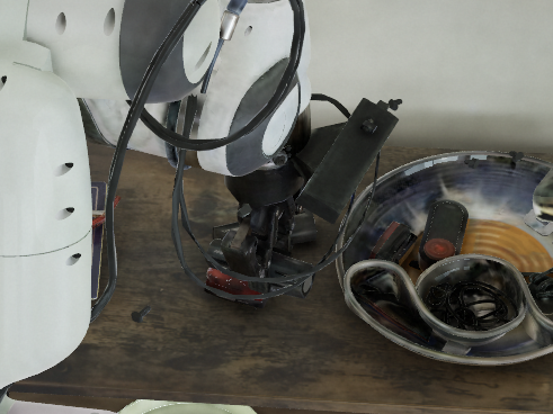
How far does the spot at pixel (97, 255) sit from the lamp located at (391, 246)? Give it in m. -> 0.29
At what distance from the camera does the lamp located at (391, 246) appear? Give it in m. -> 2.24
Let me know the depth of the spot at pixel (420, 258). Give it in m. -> 2.23
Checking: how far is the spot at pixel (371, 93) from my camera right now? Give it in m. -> 2.37
